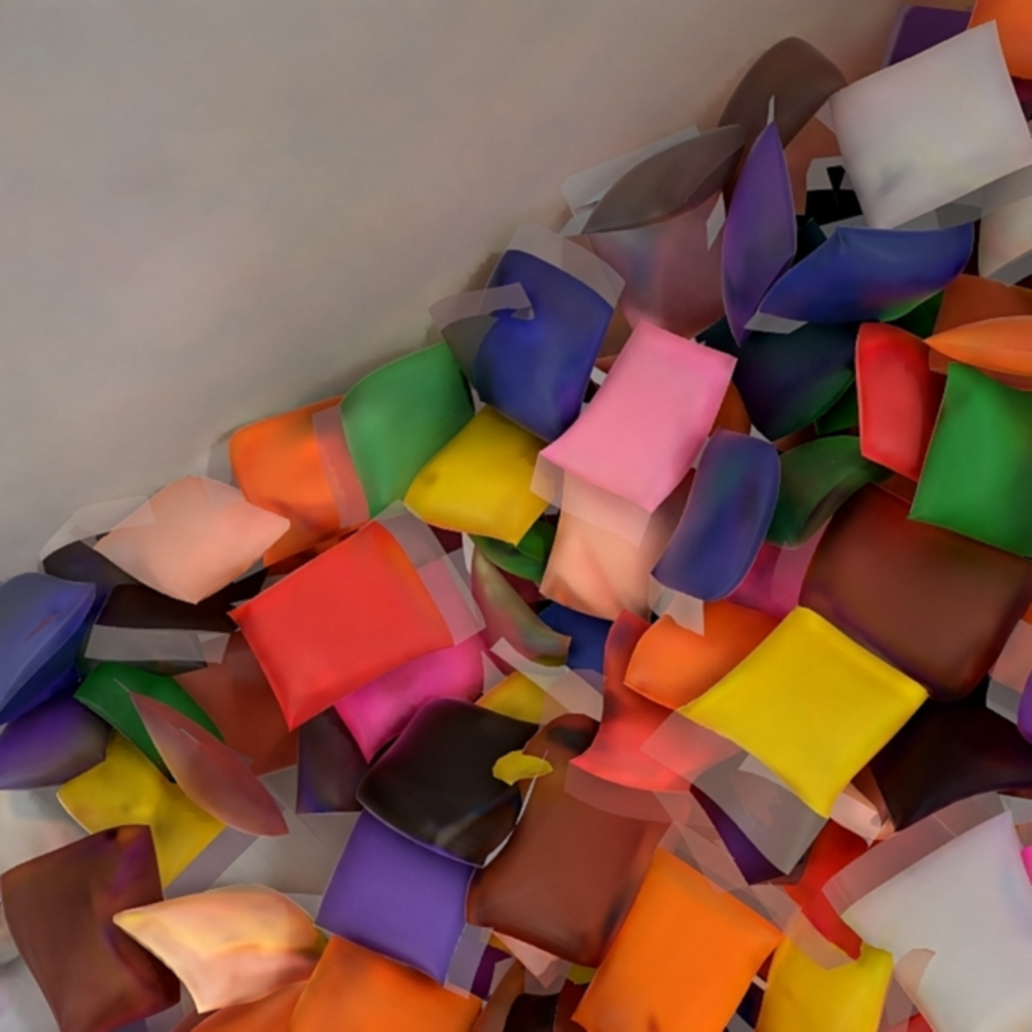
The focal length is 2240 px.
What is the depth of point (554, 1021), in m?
0.680
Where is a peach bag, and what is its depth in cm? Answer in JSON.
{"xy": [262, 945], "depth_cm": 73.1}
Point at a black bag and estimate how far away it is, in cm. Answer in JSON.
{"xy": [457, 796], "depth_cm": 69.8}
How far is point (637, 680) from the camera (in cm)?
68.3
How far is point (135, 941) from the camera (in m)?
0.734
